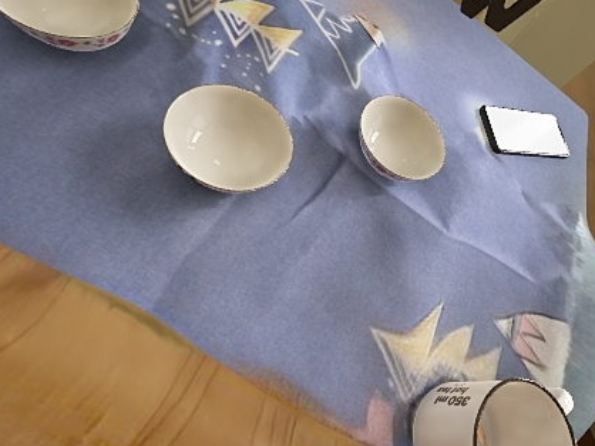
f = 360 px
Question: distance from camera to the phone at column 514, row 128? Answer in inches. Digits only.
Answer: 16.9

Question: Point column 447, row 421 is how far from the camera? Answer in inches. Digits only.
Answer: 9.0

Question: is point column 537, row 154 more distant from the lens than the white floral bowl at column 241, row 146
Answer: Yes

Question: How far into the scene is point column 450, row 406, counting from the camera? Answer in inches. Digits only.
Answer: 9.2

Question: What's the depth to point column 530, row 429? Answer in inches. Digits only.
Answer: 9.5

